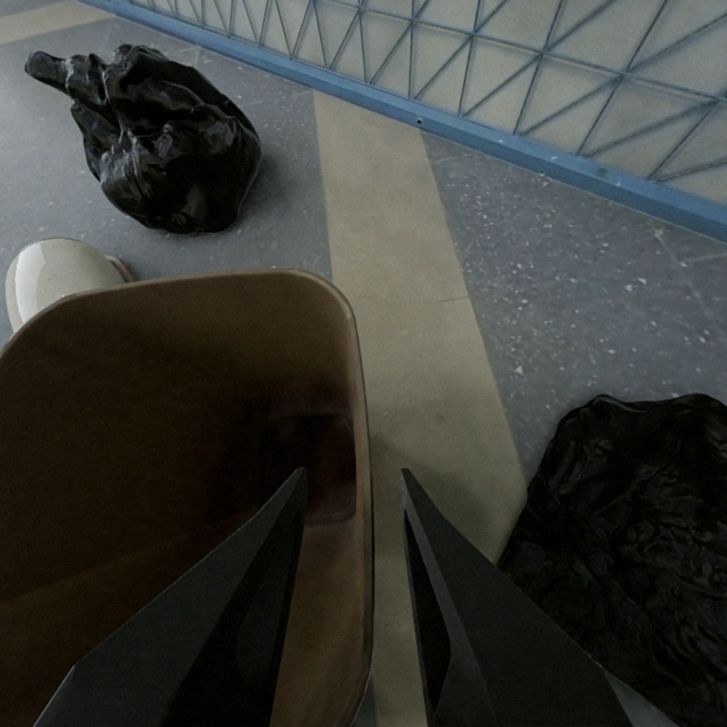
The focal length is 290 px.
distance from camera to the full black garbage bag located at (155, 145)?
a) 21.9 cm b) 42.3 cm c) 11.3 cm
b

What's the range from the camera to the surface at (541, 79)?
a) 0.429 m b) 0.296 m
a

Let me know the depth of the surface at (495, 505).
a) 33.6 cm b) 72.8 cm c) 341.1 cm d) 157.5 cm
a

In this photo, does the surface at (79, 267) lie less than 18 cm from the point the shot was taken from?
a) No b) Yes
a

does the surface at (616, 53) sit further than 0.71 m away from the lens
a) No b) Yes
a

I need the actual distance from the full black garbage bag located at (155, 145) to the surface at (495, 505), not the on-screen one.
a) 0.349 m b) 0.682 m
b

